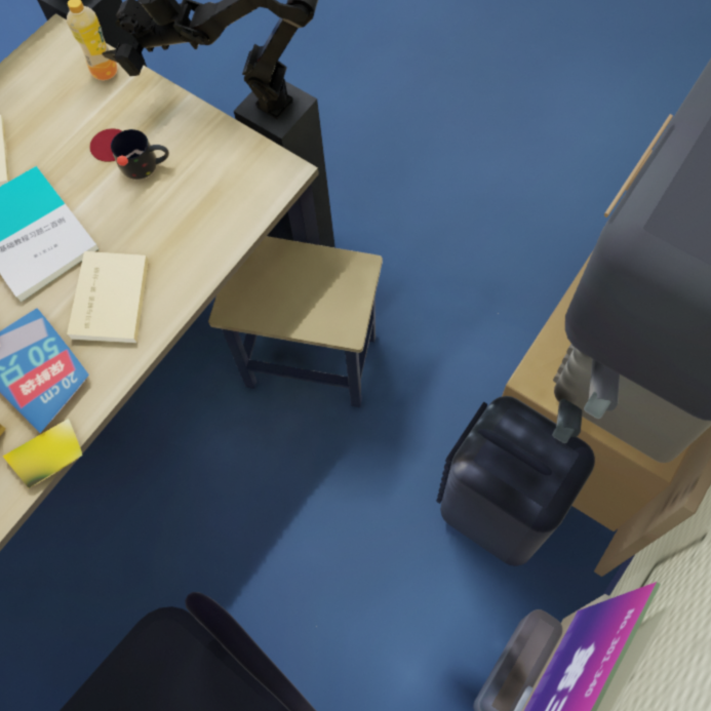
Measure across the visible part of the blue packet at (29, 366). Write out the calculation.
Actual size ~ 15.4 cm
Edges: (2, 394), (60, 337)
Size in pixels = sqrt((60 - 2)**2 + (394 - 337)**2) = 81 px
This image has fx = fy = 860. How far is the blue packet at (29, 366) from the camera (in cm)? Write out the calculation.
Depth = focal length * actual size / size in pixels = 860 * 15.4 / 81 = 163.5 cm
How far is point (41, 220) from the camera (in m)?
1.85
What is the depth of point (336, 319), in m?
2.10
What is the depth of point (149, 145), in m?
1.88
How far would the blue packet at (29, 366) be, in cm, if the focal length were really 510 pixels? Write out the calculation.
Depth = focal length * actual size / size in pixels = 510 * 15.4 / 81 = 97.0 cm
